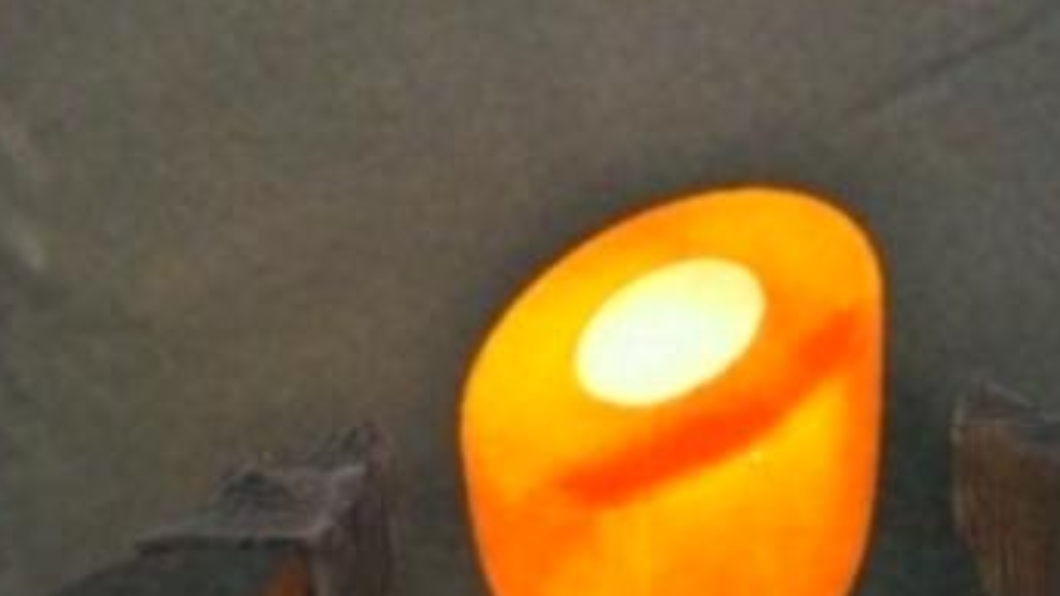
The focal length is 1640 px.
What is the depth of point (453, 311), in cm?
15.8
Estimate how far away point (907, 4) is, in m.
0.15
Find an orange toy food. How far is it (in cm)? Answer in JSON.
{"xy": [671, 511], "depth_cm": 12.4}
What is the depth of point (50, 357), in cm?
16.0
